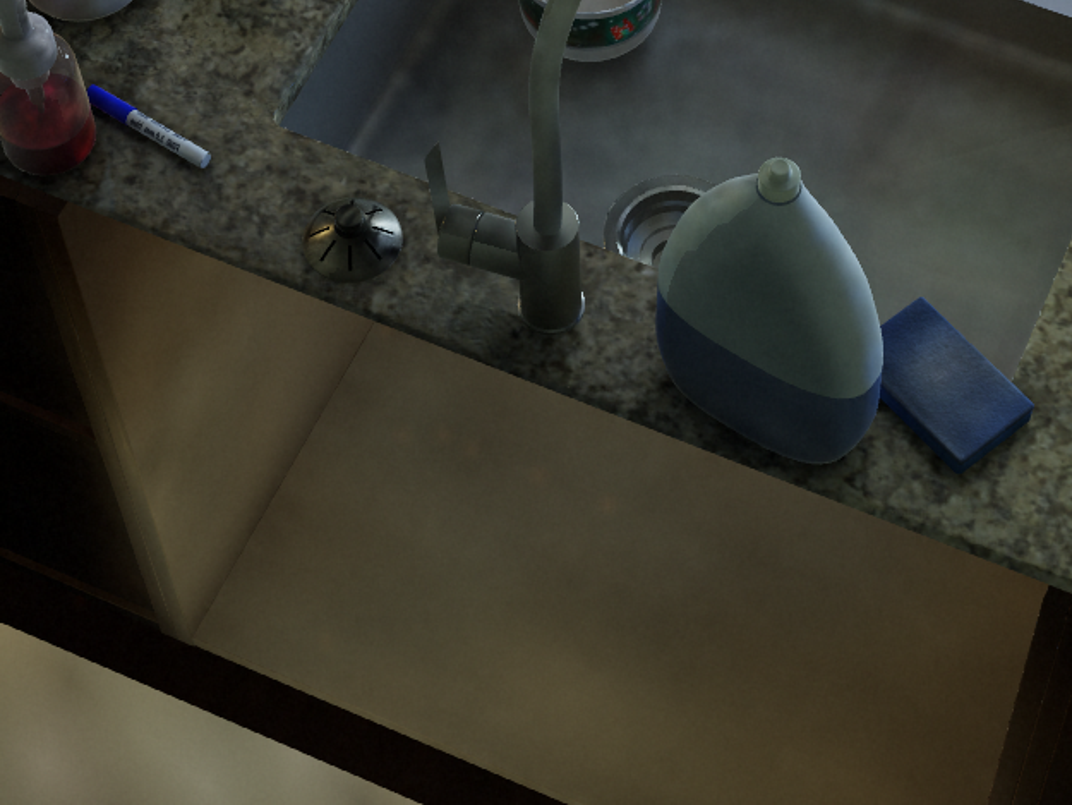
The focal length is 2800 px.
check: width of the sink drain stopper < 0.1 feet? (yes/no)
Answer:
no
Q: distance between the soap pump bottle at pixel (55, 119) and the faucet lever at pixel (450, 222)? Use feet. No need to be exact. Spell it out.
Answer:
one foot
